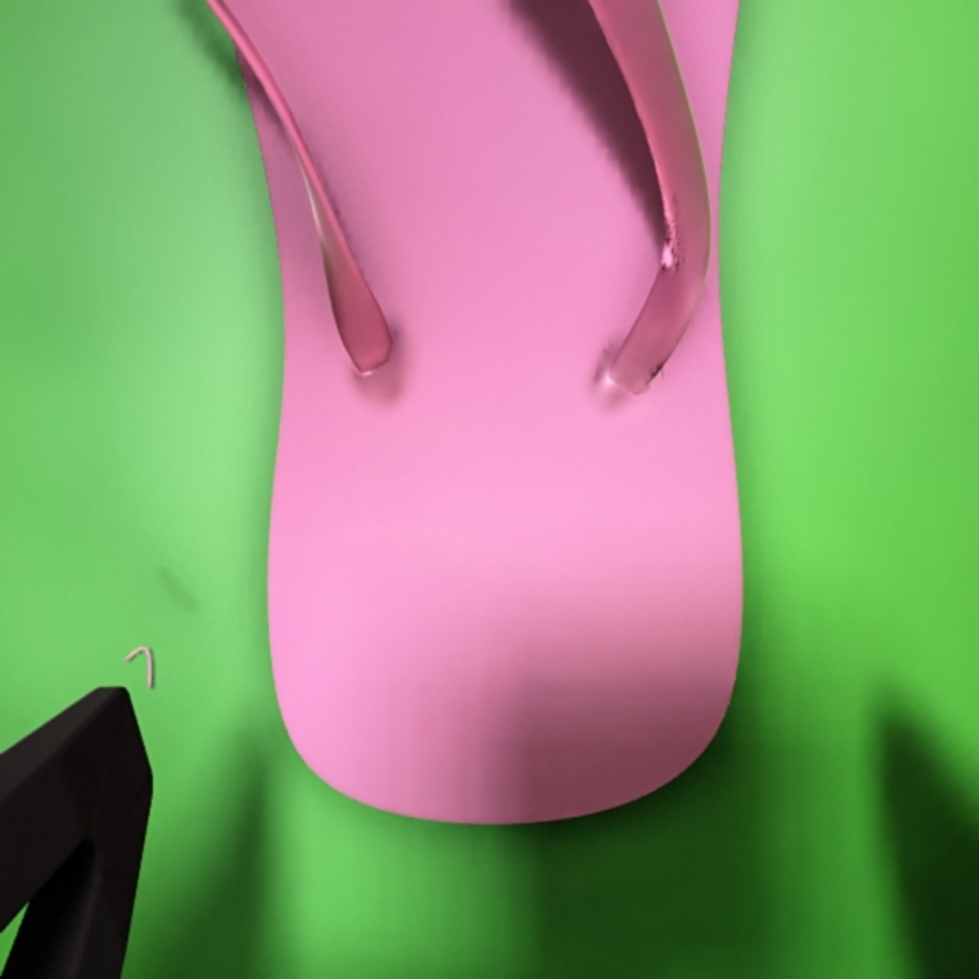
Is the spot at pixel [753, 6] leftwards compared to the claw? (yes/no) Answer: no
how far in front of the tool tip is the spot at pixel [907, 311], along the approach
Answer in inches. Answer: 3.1 inches
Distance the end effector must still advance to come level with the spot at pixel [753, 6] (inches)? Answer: 3.8 inches
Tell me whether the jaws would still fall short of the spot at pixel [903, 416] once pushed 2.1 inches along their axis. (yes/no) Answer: yes
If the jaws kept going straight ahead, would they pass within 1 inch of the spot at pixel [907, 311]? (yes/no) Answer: no
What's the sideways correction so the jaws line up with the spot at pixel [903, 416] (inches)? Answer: 2.2 inches to the right
